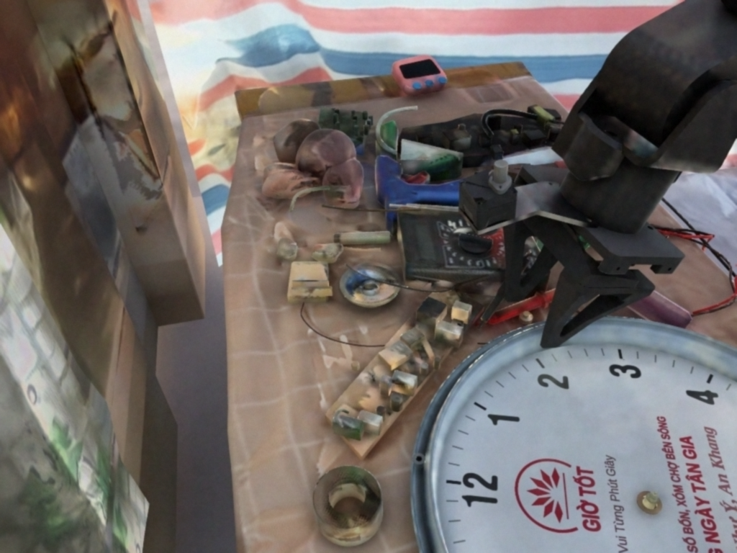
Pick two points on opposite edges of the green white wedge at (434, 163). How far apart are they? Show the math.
Real span: about 6.9 cm
Opposite edges: (400, 156), (461, 170)
Span in pixels = sqrt((461 - 400)^2 + (170 - 156)^2) = 63 px
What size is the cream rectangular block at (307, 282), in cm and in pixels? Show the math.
Real span: about 3.6 cm
Opposite edges: (288, 282), (328, 282)
Span in pixels = 328 - 288 = 40 px
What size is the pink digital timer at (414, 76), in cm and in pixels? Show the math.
Real span: about 6.4 cm
Opposite edges: (395, 81), (442, 69)
Span in pixels = sqrt((442 - 395)^2 + (81 - 69)^2) = 49 px
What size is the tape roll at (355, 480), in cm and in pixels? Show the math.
Real span: about 4.7 cm
Opposite edges: (340, 466), (357, 544)
Span in pixels = sqrt((357 - 340)^2 + (544 - 466)^2) = 80 px
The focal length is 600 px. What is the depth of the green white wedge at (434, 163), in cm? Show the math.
Depth = focal length * real span / span in pixels = 600 * 6.9 / 63 = 65.7 cm
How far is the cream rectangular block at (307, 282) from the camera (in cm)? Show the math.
Depth = focal length * real span / span in pixels = 600 * 3.6 / 40 = 54.0 cm
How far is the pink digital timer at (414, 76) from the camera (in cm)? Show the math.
Depth = focal length * real span / span in pixels = 600 * 6.4 / 49 = 78.4 cm
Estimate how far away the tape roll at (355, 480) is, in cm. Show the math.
Depth = focal length * real span / span in pixels = 600 * 4.7 / 80 = 35.2 cm
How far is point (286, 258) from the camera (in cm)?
55.8
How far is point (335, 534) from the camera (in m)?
0.359
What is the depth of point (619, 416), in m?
0.411
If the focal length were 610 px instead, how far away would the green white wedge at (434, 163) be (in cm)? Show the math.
Depth = focal length * real span / span in pixels = 610 * 6.9 / 63 = 66.8 cm
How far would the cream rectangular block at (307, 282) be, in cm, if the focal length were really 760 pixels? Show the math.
Depth = focal length * real span / span in pixels = 760 * 3.6 / 40 = 68.4 cm
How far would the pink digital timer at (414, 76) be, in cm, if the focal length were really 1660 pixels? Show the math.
Depth = focal length * real span / span in pixels = 1660 * 6.4 / 49 = 216.8 cm
